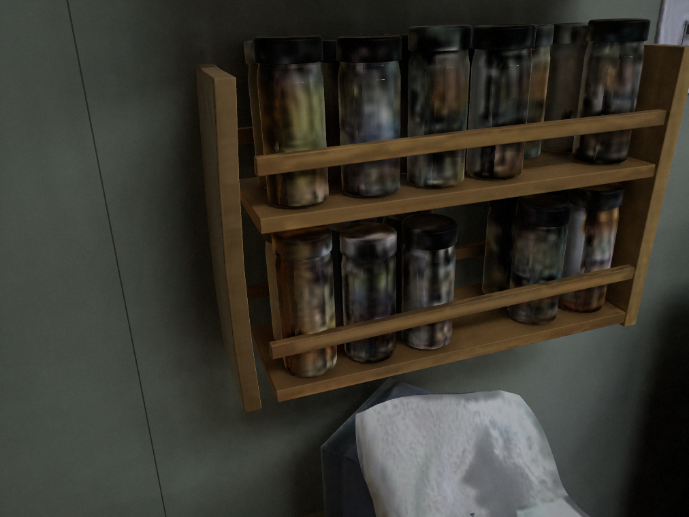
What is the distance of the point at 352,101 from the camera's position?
351 mm

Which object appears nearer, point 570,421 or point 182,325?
point 182,325

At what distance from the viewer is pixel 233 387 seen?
496mm

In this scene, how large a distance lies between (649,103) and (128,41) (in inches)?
14.67

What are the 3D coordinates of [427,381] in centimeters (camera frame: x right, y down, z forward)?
(8.5, 12.5, 58.0)

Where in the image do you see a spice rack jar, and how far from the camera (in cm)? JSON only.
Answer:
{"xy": [610, 43], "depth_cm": 39.7}

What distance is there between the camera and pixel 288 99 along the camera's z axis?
330 mm

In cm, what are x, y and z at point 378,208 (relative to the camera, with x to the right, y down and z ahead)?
(2.2, -3.2, 36.8)

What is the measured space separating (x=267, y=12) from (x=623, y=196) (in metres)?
0.312

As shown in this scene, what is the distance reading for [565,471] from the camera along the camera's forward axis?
0.728 metres

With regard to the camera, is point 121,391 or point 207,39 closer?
point 207,39

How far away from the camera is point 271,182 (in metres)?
0.357

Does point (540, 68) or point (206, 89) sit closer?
point (206, 89)

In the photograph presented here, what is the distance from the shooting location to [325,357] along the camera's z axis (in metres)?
0.407

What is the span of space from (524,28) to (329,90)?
0.131 meters

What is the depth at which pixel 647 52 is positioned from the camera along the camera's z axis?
0.420 m

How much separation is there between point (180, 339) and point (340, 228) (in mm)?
160

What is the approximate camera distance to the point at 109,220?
0.406 meters
